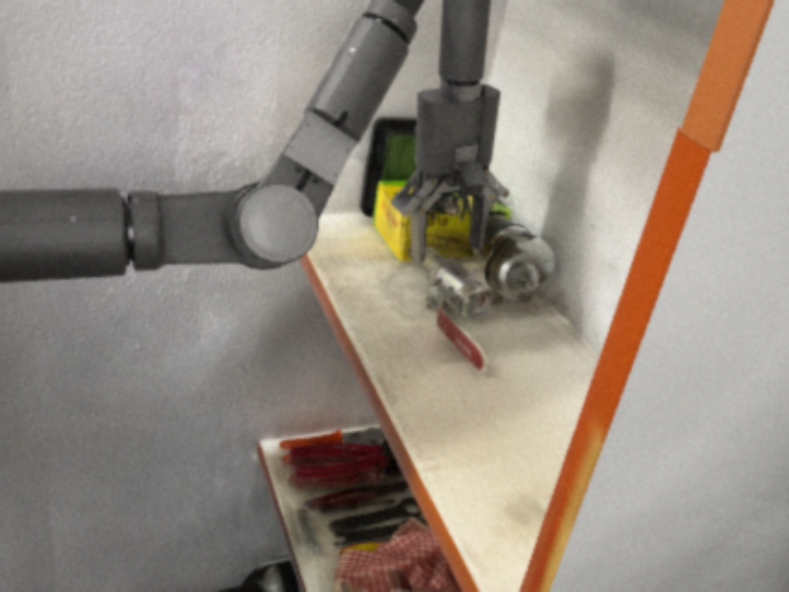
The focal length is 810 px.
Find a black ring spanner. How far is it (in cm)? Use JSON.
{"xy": [365, 518], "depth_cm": 117.2}
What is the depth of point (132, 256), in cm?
73.1
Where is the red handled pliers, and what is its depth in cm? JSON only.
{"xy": [345, 468], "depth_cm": 120.0}
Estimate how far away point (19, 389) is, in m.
1.077
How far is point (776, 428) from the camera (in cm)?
51.2
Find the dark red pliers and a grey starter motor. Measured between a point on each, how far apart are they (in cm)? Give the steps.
Dark red pliers: at (382, 491), depth ≈ 121.9 cm
Grey starter motor: at (508, 239), depth ≈ 96.1 cm
Offset across the image ≈ 39.9 cm
Depth offset = 121.9 - 96.1 = 25.8 cm
Straight-line distance = sqrt(offset across the image^2 + depth offset^2) = sqrt(39.9^2 + 25.8^2) = 47.5 cm
